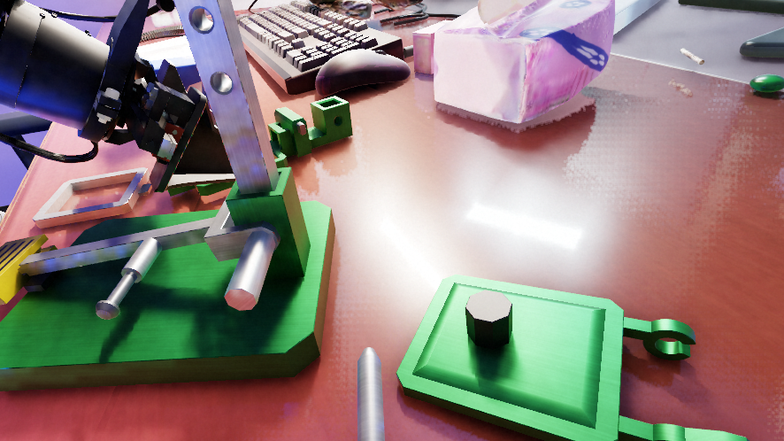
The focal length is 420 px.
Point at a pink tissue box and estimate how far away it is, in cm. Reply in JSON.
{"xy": [537, 40], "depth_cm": 30.0}
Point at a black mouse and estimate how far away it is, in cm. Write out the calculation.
Pixel: (374, 71)
Endpoints: (315, 77), (402, 60)
Size in the image = sqrt((402 - 315)**2 + (77 - 60)**2) = 89 px
True size ~ 9.7 cm
Depth = focal length * true size / size in the image = 420 * 9.7 / 89 = 45.8 cm
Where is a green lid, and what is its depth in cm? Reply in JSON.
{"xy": [552, 391], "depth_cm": 14.0}
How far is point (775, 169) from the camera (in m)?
0.245
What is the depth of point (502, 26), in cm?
33.2
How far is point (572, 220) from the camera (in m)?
0.231
